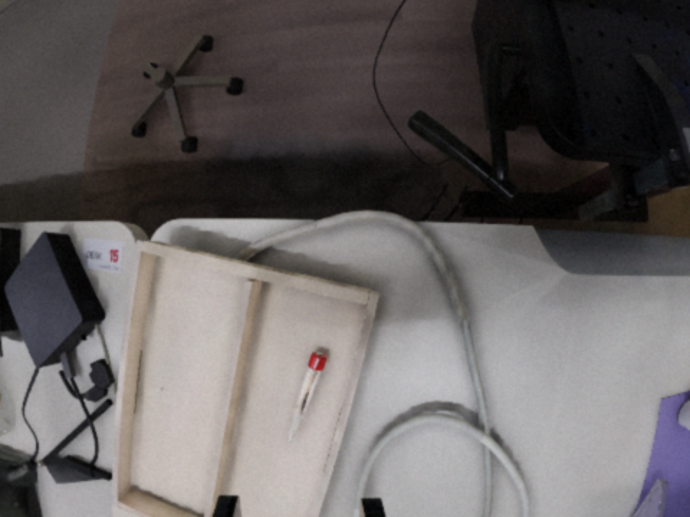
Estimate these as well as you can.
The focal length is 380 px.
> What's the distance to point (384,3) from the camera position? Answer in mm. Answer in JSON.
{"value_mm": 1005}
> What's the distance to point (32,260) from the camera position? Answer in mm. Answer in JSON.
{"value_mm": 287}
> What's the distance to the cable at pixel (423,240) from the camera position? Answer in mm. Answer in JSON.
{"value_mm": 264}
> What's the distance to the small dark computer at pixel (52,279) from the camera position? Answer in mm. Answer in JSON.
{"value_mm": 282}
